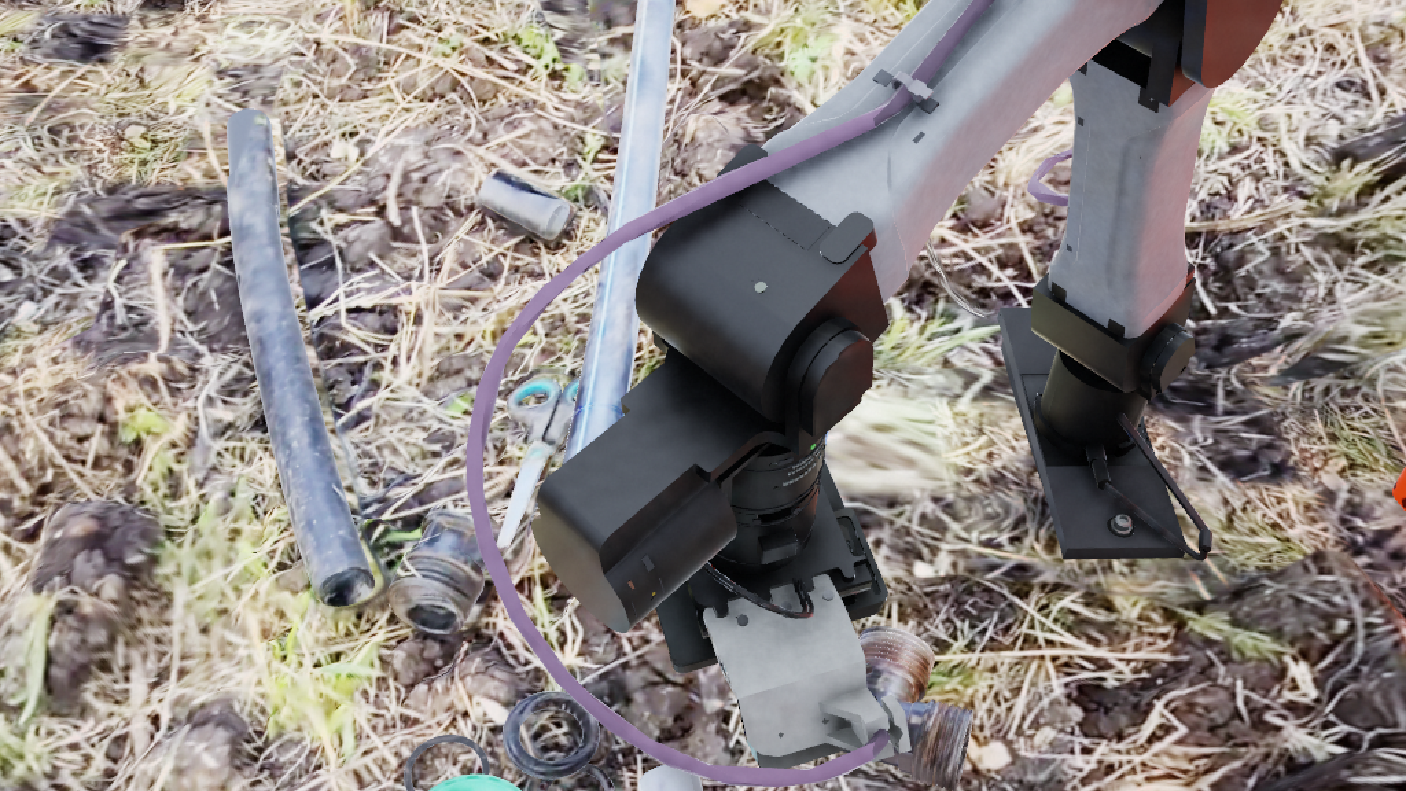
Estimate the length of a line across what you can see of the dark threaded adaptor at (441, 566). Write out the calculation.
Actual size: about 4.8 cm
Opposite edges: (409, 549), (483, 588)
Size in the image = sqrt((483 - 409)^2 + (588 - 549)^2) = 84 px
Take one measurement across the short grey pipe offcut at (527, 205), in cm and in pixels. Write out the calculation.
Actual size: about 6.9 cm
Opposite edges: (483, 181), (565, 225)
Size in the image = sqrt((565 - 483)^2 + (225 - 181)^2) = 93 px
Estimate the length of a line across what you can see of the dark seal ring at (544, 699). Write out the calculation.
Actual size: about 5.2 cm
Opposite edges: (516, 706), (582, 767)
Size in the image = sqrt((582 - 516)^2 + (767 - 706)^2) = 90 px
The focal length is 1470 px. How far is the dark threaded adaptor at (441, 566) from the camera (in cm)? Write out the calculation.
Distance = focal length * actual size / size in the image = 1470 * 4.8 / 84 = 84.0 cm
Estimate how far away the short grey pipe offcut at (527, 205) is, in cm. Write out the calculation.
Distance = focal length * actual size / size in the image = 1470 * 6.9 / 93 = 109.1 cm
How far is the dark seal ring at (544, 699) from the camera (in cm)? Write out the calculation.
Distance = focal length * actual size / size in the image = 1470 * 5.2 / 90 = 84.9 cm
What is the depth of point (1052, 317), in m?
0.844
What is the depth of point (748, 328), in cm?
51.2
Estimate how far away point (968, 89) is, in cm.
53.3
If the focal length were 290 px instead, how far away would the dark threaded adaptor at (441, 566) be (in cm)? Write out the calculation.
Distance = focal length * actual size / size in the image = 290 * 4.8 / 84 = 16.6 cm
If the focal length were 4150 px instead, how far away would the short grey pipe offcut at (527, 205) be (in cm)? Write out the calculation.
Distance = focal length * actual size / size in the image = 4150 * 6.9 / 93 = 307.9 cm
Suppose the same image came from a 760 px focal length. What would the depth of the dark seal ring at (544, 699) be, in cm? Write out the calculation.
Distance = focal length * actual size / size in the image = 760 * 5.2 / 90 = 43.9 cm
